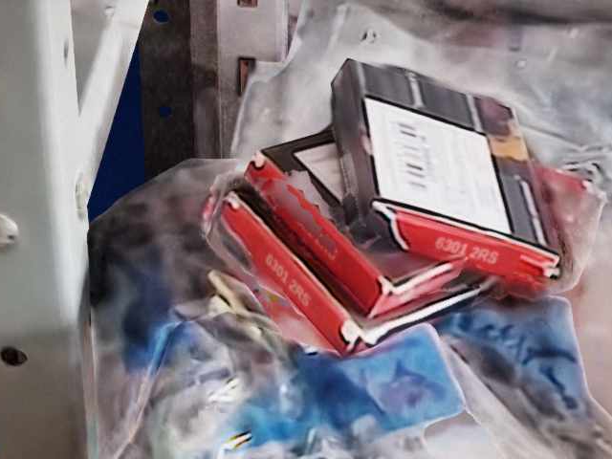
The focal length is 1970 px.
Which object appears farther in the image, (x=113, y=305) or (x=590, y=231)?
(x=590, y=231)

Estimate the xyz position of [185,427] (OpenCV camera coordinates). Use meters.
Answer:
(-0.042, 0.068, 0.677)

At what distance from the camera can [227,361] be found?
68.0cm

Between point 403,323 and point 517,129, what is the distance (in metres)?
0.105

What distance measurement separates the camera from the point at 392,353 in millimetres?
677

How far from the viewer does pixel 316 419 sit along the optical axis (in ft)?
2.216

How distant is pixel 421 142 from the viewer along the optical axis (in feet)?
2.349

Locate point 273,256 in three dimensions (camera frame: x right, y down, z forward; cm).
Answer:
(-1.1, 1.0, 69.1)

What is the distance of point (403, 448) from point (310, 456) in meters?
0.032

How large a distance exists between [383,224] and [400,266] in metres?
0.016

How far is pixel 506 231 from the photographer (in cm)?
70.4

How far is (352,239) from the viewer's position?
67.9cm

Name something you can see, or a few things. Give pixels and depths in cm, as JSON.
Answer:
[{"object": "bearing box", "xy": [444, 175], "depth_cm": 70.9}, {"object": "clear plastic bag", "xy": [170, 273], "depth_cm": 69.2}]

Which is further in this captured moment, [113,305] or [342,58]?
[342,58]

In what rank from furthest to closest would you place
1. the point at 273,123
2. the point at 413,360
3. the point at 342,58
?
the point at 273,123 → the point at 342,58 → the point at 413,360

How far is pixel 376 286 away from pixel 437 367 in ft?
0.116

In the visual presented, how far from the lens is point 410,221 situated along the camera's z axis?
686 mm

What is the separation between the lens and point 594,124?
0.808m
